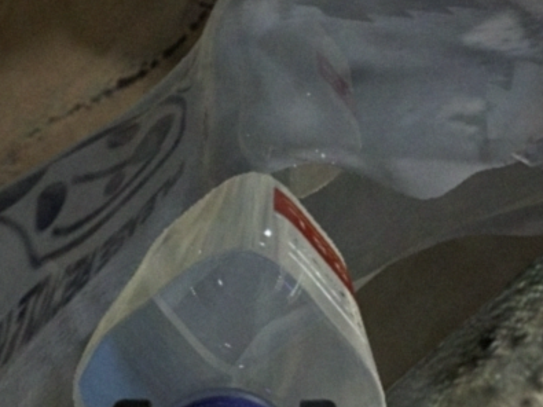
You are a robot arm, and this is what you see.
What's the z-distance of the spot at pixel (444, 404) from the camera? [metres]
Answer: 0.233 metres
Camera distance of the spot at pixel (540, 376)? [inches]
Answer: 8.9 inches
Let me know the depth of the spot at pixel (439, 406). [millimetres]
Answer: 234 millimetres
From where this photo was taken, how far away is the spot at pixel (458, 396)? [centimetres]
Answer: 23.1 centimetres
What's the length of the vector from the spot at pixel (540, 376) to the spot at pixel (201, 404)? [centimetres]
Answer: 9.6 centimetres
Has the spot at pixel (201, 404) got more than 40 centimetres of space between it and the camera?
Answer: no
